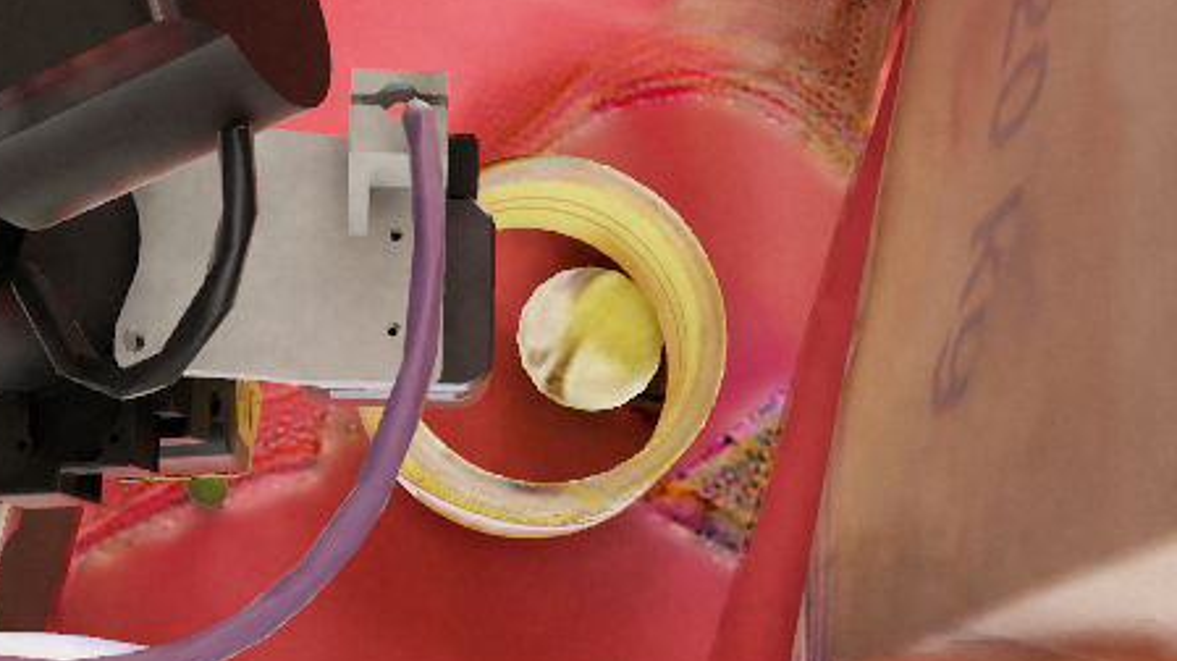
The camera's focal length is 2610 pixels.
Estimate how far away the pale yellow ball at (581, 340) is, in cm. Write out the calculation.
Actual size ≈ 3.6 cm
Opposite edges: (521, 352), (660, 325)
Size in pixels = √((660 − 521)² + (352 − 325)²) = 142 px
Distance from the camera = focal length × actual size / size in pixels = 2610 × 3.6 / 142 = 66.2 cm
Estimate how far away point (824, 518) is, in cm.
67.7
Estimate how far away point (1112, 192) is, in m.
0.473
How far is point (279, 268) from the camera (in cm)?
53.7
